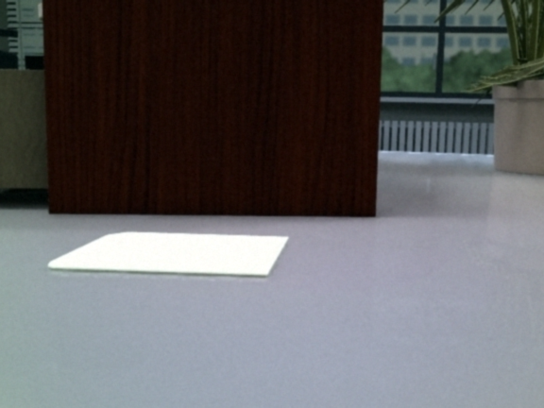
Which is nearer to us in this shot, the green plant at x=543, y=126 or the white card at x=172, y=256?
The white card
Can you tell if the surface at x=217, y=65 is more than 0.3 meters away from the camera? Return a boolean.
True
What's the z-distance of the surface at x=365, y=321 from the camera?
0.241 meters
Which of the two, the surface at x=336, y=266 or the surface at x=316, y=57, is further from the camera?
The surface at x=316, y=57
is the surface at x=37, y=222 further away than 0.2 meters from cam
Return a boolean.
True
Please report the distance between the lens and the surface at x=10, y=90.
0.481 meters
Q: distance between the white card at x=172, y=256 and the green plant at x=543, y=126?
0.657 meters
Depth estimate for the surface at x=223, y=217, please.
0.472 meters
